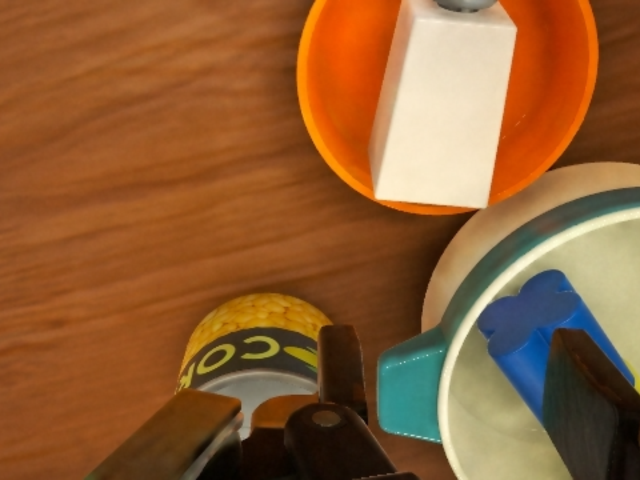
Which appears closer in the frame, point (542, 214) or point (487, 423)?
point (542, 214)

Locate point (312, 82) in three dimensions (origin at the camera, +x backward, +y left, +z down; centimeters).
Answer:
(-26.2, 0.2, -5.1)

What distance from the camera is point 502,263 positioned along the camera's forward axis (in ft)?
0.794

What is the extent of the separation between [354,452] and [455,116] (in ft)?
0.470

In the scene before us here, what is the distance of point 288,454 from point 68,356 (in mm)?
210

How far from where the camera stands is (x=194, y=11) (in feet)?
0.867

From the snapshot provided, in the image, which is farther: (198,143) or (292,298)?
(292,298)

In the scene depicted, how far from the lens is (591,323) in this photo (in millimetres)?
274

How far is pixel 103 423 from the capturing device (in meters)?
0.323

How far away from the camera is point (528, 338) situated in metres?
0.274

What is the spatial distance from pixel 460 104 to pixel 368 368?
123 mm

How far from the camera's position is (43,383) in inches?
12.39

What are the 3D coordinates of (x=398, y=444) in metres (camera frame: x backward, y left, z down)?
(-0.332, -0.032, 0.083)

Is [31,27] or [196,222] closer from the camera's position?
[31,27]

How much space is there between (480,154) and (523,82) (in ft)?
0.146

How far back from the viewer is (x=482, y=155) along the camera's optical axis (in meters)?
0.242

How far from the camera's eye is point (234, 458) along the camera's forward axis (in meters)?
0.113

